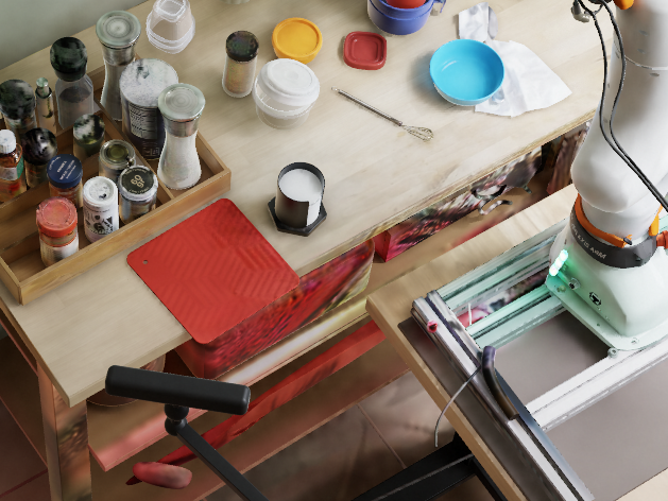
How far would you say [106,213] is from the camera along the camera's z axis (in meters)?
2.693

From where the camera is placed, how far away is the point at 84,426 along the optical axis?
9.804ft

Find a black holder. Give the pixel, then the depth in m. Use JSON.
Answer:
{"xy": [289, 219], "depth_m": 2.788}

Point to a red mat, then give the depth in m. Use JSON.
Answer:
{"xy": [223, 255], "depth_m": 2.780}

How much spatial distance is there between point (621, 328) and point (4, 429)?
1347 millimetres

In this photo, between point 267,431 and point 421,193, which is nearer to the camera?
point 421,193

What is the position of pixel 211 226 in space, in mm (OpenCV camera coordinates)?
(-179, -35, 2803)

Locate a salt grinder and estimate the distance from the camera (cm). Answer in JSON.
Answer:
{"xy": [172, 171], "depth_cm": 279.3}

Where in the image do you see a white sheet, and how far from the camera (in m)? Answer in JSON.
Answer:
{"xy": [526, 88], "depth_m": 2.973}

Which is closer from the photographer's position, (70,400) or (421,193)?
(70,400)

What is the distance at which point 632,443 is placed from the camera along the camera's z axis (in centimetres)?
273.3

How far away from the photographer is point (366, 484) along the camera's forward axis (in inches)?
141.70

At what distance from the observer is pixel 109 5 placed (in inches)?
116.78

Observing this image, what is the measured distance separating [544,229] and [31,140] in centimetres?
78.4

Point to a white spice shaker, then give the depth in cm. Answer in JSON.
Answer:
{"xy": [96, 202], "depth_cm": 267.1}

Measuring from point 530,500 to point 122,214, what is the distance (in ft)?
2.335

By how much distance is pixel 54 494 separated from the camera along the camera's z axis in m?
3.199

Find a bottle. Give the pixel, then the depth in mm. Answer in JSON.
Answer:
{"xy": [61, 59], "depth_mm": 2710}

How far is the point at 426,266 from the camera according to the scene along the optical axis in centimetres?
286.3

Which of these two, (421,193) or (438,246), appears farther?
(438,246)

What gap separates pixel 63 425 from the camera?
2.936 metres

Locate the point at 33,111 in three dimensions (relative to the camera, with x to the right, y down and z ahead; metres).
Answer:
(-0.434, -0.200, 2.761)

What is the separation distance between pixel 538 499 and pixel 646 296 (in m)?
0.329
